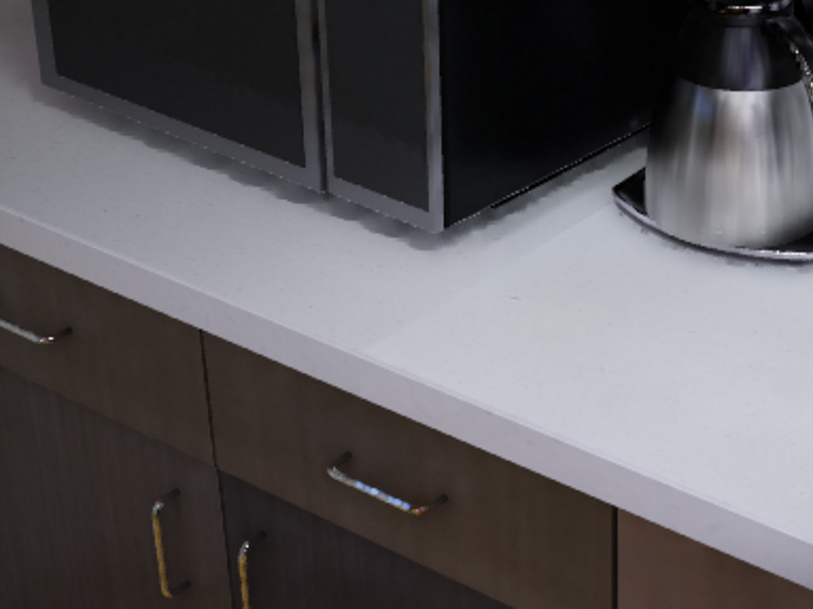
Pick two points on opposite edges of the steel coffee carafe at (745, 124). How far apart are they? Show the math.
Real span ~ 18.8 cm
Edge pixels: (745, 14), (745, 246)
Apparent span = 246 - 14 = 232 px
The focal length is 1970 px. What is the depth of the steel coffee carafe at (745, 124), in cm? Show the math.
Distance from the camera = focal length * real span / apparent span = 1970 * 18.8 / 232 = 159.6 cm
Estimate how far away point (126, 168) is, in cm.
174.7
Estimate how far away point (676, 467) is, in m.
1.337
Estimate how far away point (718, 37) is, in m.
1.550
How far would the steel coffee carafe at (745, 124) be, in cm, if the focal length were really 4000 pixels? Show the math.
Distance from the camera = focal length * real span / apparent span = 4000 * 18.8 / 232 = 324.1 cm
